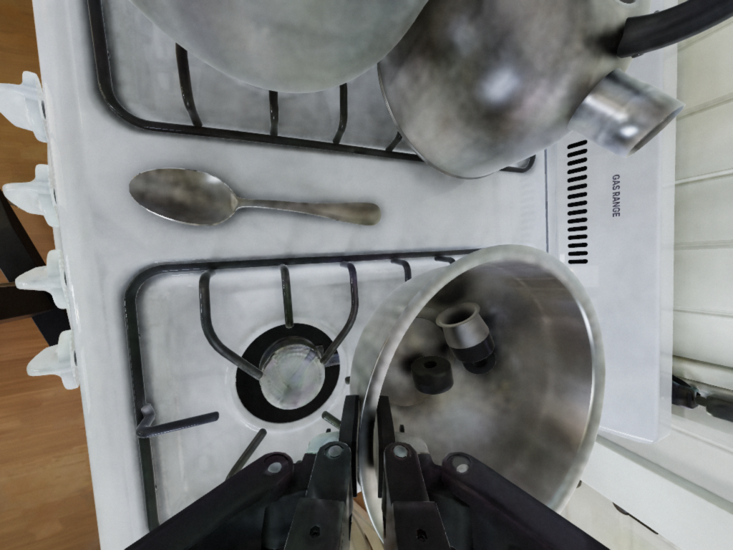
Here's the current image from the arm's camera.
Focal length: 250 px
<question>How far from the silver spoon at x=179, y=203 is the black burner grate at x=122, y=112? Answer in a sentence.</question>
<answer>The real-world distance between the black burner grate at x=122, y=112 and the silver spoon at x=179, y=203 is approximately 7.2cm.</answer>
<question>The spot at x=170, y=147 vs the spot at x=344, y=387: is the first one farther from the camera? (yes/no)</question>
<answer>No</answer>
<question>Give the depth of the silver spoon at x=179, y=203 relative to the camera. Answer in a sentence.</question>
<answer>The estimated depth of the silver spoon at x=179, y=203 from the camera is 19.0cm.</answer>
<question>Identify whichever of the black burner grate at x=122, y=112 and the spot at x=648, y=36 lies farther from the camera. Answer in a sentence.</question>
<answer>Between the black burner grate at x=122, y=112 and the spot at x=648, y=36, the object deeper in the scene is the black burner grate at x=122, y=112.</answer>
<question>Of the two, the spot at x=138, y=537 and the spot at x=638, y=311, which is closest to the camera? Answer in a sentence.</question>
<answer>Out of the spot at x=138, y=537 and the spot at x=638, y=311, closest to the camera is the spot at x=138, y=537.</answer>
